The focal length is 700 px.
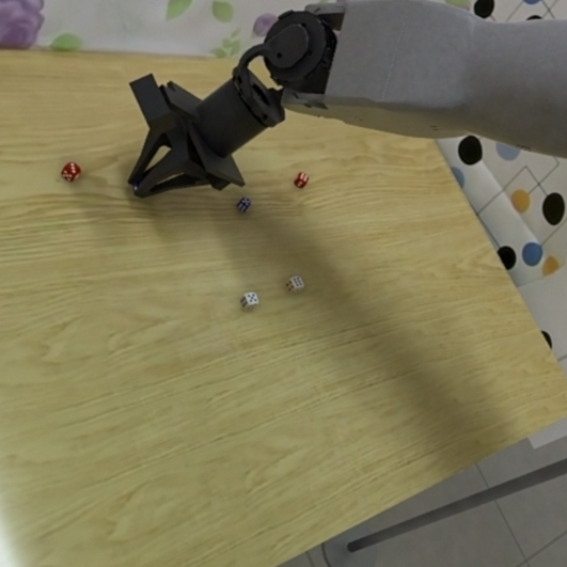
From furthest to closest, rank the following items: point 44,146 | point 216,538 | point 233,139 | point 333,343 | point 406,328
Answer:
1. point 406,328
2. point 333,343
3. point 44,146
4. point 233,139
5. point 216,538

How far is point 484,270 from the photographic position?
990mm

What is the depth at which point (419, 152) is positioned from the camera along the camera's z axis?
1055mm

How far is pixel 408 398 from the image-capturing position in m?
0.80

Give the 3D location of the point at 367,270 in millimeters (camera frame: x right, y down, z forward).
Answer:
(105, -16, 871)

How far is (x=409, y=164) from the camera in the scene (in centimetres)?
102.7

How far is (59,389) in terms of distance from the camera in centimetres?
60.5

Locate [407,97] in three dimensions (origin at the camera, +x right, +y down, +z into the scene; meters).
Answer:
(0.100, -0.149, 0.570)

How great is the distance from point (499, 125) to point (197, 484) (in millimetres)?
399

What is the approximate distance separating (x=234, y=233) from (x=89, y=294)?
193mm

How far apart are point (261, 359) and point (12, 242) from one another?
263 millimetres

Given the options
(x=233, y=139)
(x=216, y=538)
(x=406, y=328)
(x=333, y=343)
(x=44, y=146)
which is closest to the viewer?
(x=216, y=538)

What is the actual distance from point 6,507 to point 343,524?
0.31m

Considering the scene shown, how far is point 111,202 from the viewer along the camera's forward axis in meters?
0.73

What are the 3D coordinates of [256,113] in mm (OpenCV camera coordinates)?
(-24, -156, 660)

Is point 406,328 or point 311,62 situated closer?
point 311,62

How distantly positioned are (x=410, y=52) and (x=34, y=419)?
42.9cm

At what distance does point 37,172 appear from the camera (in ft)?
2.32

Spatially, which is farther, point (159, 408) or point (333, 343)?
point (333, 343)

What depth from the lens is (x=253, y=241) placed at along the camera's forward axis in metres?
0.80

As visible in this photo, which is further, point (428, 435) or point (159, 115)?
point (428, 435)

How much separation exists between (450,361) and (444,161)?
357 millimetres

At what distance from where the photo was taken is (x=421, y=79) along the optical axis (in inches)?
22.30
